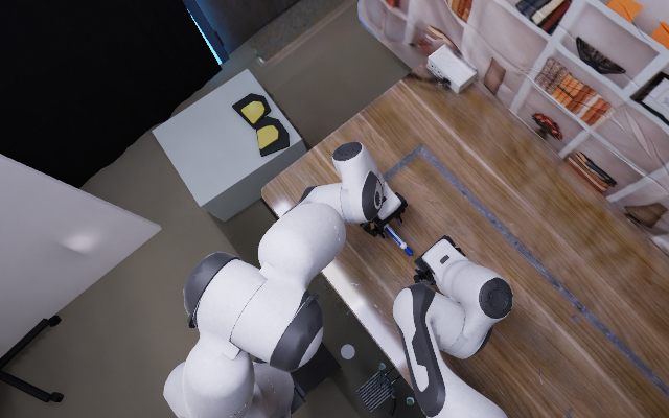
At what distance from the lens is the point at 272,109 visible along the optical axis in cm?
204.2

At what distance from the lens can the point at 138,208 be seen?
7.630 ft

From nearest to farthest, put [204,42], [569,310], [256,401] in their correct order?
1. [256,401]
2. [569,310]
3. [204,42]

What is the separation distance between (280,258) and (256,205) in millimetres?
1658

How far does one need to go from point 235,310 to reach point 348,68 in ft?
6.659

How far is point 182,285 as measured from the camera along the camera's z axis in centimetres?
218.0

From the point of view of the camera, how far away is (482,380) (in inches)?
43.59

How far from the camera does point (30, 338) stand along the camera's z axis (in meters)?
2.103

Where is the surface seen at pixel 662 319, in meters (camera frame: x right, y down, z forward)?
(0.828, 0.279, 1.093)

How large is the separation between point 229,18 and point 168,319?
1.592 metres

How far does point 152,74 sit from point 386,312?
1.719 meters

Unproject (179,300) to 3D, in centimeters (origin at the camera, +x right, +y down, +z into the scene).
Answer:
(-77.6, 45.7, 216.2)

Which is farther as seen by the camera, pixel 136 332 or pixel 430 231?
pixel 136 332

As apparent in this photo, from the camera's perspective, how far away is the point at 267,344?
1.927ft

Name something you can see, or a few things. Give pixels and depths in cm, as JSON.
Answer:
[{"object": "white power strip box", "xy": [457, 71], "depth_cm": 129.6}, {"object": "light grey box", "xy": [249, 133], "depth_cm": 202.3}]

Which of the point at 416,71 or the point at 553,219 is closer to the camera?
the point at 553,219

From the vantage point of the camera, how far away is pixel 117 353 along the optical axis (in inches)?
83.84

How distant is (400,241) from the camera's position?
121.0 centimetres
